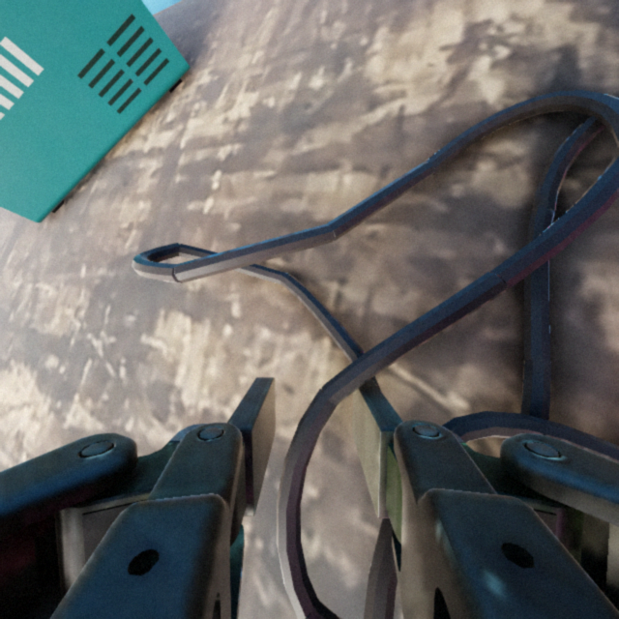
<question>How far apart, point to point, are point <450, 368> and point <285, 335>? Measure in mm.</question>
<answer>That's roughly 78 millimeters.</answer>
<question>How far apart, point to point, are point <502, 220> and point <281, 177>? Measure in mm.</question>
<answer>That's roughly 127 millimeters.</answer>
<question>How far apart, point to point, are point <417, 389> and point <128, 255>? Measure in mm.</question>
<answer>That's roughly 233 millimeters.</answer>
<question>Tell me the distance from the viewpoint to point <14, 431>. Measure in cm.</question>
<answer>21.5 centimeters.</answer>
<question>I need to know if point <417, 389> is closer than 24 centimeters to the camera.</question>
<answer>yep</answer>
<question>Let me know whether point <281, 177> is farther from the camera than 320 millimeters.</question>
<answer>nope</answer>
